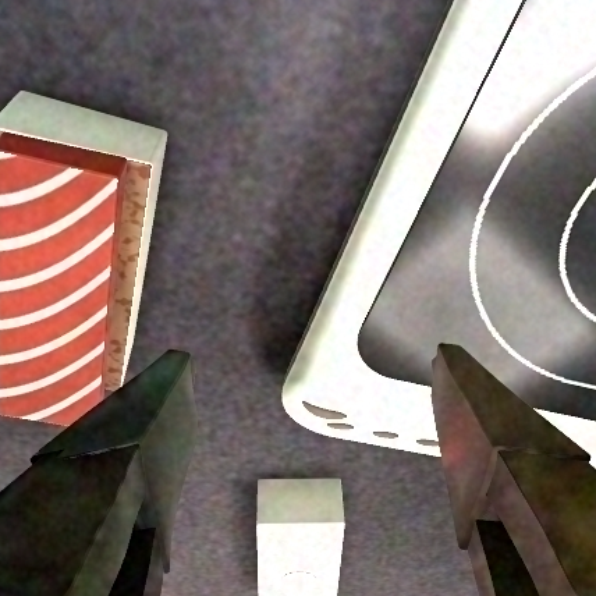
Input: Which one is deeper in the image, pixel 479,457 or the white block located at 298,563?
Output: The white block located at 298,563
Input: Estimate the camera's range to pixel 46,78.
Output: About 17.0 cm
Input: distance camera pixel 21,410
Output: About 19.1 cm
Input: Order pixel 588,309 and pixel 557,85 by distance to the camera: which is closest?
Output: Pixel 557,85
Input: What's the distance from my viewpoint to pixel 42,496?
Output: About 9.0 cm
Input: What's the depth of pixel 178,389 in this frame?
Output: About 11.7 cm
